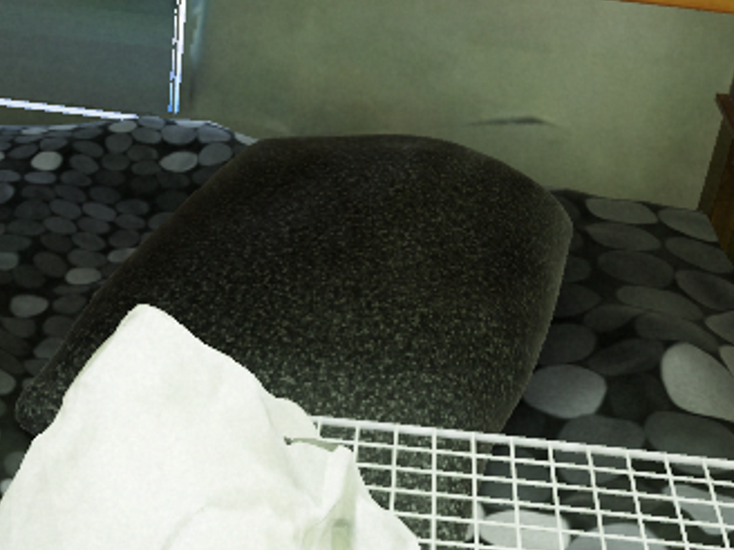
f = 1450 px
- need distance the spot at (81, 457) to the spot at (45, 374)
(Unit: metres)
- Around 0.67 meters.
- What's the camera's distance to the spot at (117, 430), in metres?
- Somewhere near 0.84 meters.
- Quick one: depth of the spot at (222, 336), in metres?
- It's 1.46 meters away.
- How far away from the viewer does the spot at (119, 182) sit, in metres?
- The spot at (119, 182) sits about 1.96 meters away.
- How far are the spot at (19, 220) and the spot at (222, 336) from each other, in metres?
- Straight line: 0.50 meters.
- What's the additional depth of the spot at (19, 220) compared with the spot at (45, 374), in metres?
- by 0.35 meters
